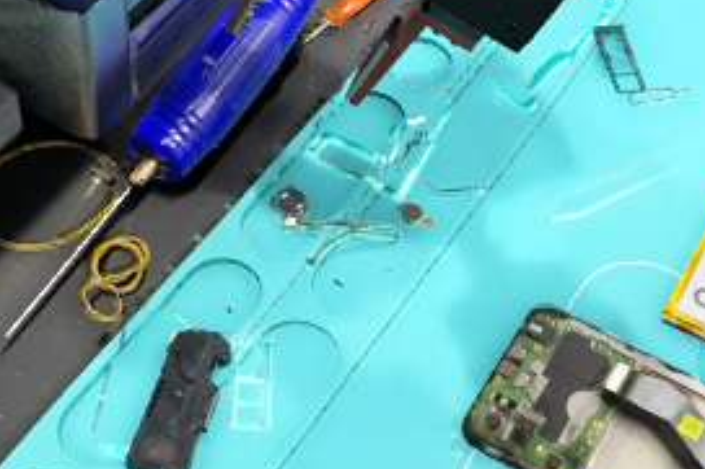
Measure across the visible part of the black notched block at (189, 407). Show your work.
Real span ≈ 2.5 cm
Endpoints: (152, 393), (212, 416)
Span in the image = sqrt((212 - 152)^2 + (416 - 393)^2) = 64 px
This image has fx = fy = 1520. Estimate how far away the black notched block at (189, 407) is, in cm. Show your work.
Depth = focal length * real span / span in the image = 1520 * 2.5 / 64 = 59.4 cm
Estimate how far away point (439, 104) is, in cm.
71.0
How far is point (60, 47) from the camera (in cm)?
64.4
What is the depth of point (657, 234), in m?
0.675
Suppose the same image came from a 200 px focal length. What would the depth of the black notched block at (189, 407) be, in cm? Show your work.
Depth = focal length * real span / span in the image = 200 * 2.5 / 64 = 7.8 cm
